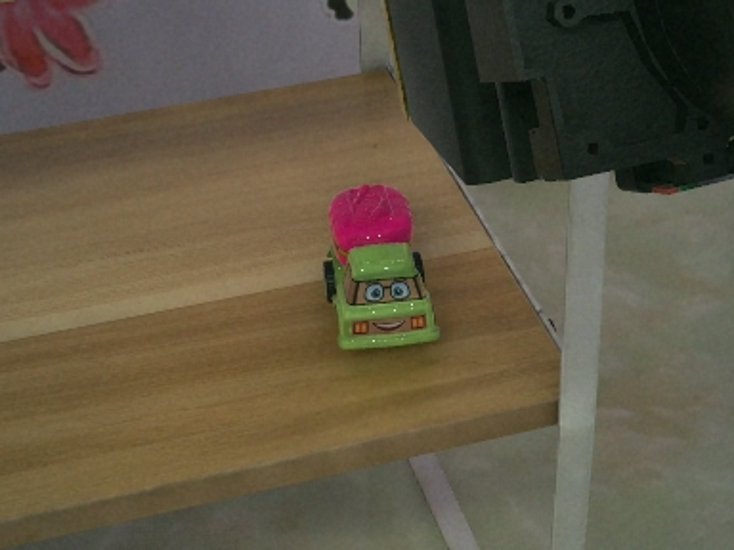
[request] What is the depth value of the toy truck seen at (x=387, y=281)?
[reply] 579 mm.
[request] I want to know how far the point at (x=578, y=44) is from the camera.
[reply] 314 mm.
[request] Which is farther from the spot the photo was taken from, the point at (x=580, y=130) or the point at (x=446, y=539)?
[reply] The point at (x=446, y=539).
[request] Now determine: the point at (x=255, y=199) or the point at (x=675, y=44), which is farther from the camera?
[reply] The point at (x=255, y=199).
